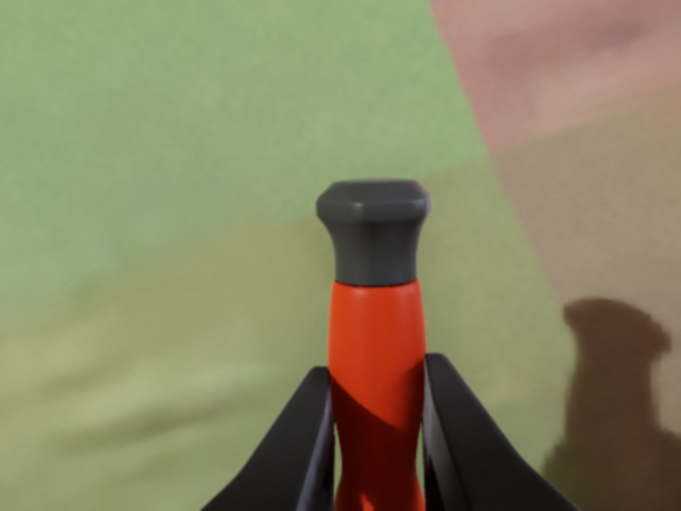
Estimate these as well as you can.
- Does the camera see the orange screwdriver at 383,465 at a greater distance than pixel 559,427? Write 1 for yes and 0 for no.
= 0
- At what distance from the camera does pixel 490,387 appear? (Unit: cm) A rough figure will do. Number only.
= 17
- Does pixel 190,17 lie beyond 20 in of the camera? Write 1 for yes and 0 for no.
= 0
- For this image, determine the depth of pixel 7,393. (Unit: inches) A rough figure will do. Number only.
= 7
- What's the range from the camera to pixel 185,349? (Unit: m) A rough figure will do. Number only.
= 0.17
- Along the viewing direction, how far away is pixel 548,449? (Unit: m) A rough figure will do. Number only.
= 0.17
